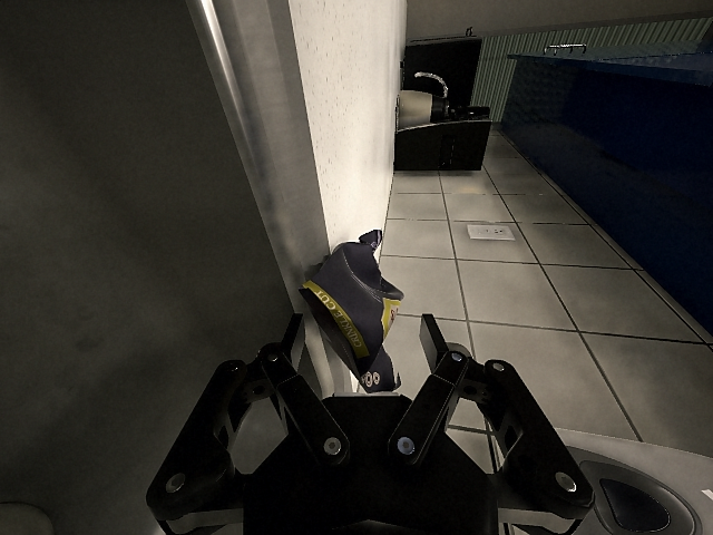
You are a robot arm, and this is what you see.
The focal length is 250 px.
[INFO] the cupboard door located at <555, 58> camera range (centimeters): 91.9
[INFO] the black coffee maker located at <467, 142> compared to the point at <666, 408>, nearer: point at <666, 408>
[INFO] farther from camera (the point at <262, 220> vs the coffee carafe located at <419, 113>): coffee carafe located at <419, 113>
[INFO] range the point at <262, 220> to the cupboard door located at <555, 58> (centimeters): 133.1
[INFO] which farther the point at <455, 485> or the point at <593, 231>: point at <593, 231>
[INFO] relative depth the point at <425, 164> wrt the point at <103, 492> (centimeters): 89.1
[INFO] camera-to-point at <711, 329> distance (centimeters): 46.0
